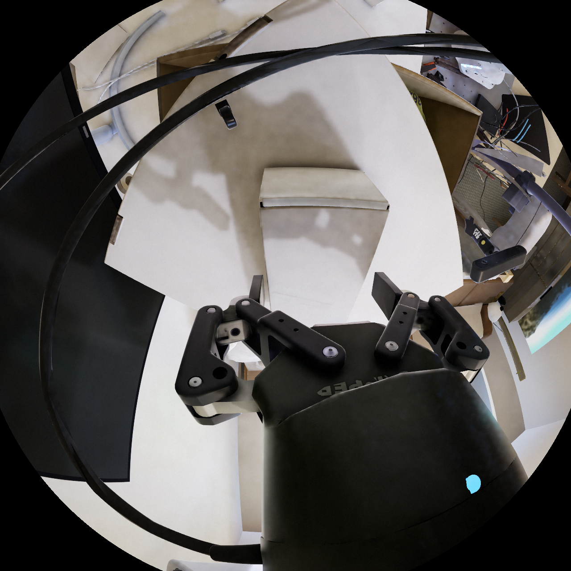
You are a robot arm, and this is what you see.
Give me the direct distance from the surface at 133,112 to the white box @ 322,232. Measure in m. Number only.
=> 0.48
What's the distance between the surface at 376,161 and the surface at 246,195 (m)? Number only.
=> 0.10
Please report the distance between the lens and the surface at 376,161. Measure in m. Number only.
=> 0.13
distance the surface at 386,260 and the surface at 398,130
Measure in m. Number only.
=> 0.14
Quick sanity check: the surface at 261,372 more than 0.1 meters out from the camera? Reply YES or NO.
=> NO
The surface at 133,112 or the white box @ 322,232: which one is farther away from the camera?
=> surface at 133,112
